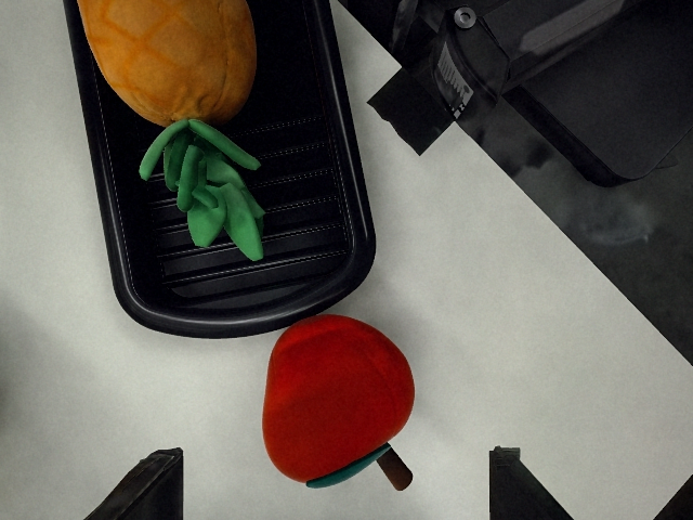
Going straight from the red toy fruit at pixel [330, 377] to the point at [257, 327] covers 6.2 centimetres.
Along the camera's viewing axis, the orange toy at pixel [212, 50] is 15.9 centimetres out.
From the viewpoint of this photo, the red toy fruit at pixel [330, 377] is 14.6 centimetres away.
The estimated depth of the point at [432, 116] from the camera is 22.3 centimetres.
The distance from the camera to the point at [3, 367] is 21.5 centimetres.
